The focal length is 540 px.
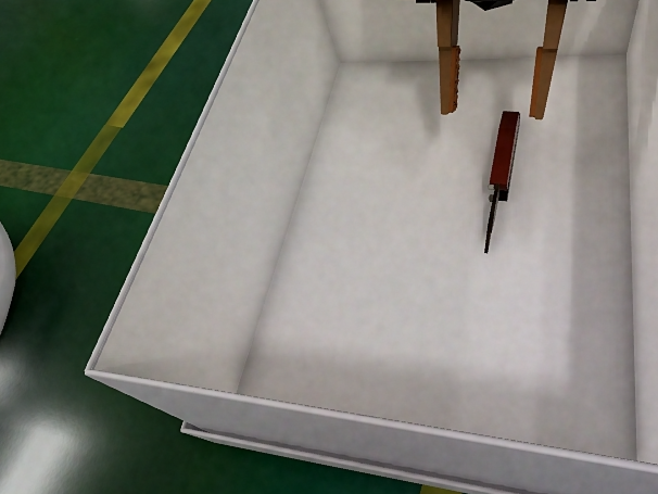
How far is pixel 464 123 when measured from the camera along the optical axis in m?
0.381

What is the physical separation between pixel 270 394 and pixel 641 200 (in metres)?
0.234

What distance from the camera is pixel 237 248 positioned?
31.5 centimetres

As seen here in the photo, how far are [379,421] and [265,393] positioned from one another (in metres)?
0.157

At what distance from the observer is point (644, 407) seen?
0.243 meters

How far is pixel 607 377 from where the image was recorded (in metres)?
0.272

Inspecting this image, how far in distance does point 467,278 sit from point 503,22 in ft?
0.623

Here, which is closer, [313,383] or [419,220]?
[313,383]

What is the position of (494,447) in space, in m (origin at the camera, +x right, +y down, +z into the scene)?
(0.051, 0.063, 0.166)

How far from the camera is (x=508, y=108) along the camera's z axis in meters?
0.377

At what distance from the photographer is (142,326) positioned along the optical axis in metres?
0.244

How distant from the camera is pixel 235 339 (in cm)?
32.0

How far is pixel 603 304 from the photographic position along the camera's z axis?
291 millimetres

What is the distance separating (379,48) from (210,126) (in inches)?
7.83

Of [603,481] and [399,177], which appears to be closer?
[603,481]

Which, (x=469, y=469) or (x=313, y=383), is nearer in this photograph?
(x=469, y=469)

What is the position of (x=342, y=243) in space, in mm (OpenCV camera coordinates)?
(9, -2, 358)

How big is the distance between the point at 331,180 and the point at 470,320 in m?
0.144

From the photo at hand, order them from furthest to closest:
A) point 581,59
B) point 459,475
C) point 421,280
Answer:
point 581,59 > point 421,280 > point 459,475

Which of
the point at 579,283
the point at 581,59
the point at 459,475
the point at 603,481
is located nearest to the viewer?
the point at 603,481

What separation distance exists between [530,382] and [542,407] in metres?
0.014

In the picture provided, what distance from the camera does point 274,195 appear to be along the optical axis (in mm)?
354

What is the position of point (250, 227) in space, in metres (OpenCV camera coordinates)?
(-0.047, -0.012, 0.327)
